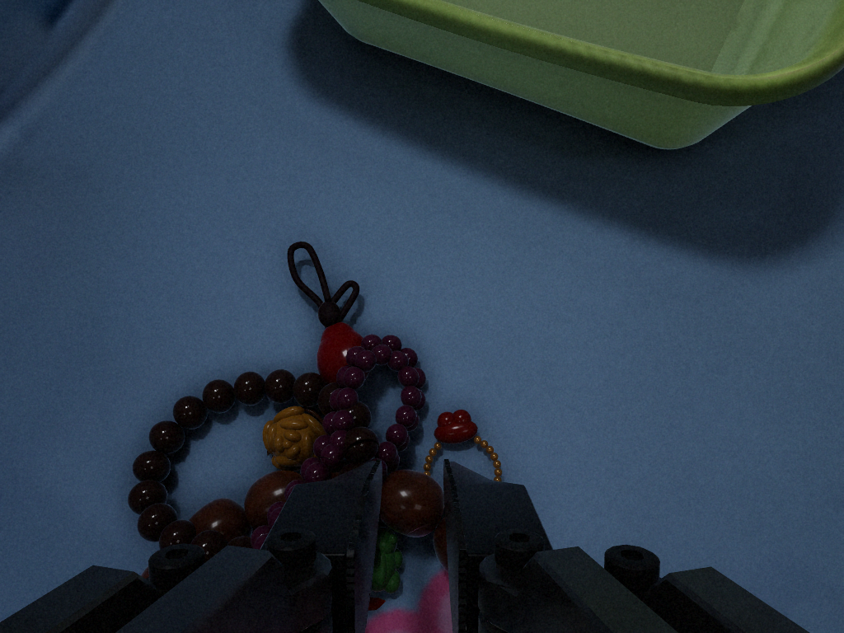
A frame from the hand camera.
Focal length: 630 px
<question>Tell me how far into the scene the red charm located at (345, 336) sits, measured from the camera. Report lengths in mm.</question>
<answer>186</answer>
<question>Tell me how far into the scene the dark purple bead bracelet located at (368, 356) sits, measured from the camera. Report lengths in mm.</question>
<answer>178</answer>
<question>Tell me how far into the scene the dark brown bead bracelet located at (191, 412) sits, measured from the camera. Report lengths in mm.</question>
<answer>184</answer>
<question>Tell me how far into the scene the spot at (626, 64) sits, measured from the camera. Report lengths in mm.</question>
<answer>155</answer>
<question>Tell me how far into the scene the spot at (305, 379) sits, measured from the camera. Report lengths in mm.</question>
<answer>182</answer>
<question>Tell me how far into the scene the spot at (698, 25) sits, measured from the camera. Report lengths in mm.</question>
<answer>223</answer>
